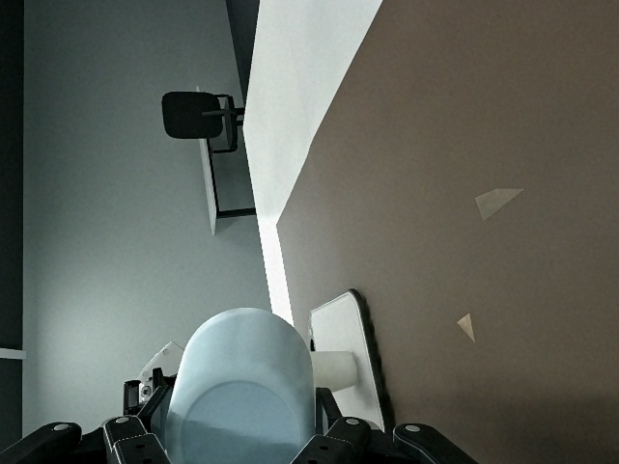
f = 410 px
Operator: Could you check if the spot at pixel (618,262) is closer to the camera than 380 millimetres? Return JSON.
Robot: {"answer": true}
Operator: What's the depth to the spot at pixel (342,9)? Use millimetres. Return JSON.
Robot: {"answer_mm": 636}
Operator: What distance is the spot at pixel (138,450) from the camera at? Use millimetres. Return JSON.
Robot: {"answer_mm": 101}
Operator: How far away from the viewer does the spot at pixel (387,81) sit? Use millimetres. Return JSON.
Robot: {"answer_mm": 535}
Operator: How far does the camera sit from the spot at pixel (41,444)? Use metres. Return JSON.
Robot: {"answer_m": 0.109}
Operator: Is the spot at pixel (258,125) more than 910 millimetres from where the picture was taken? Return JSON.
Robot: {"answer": true}
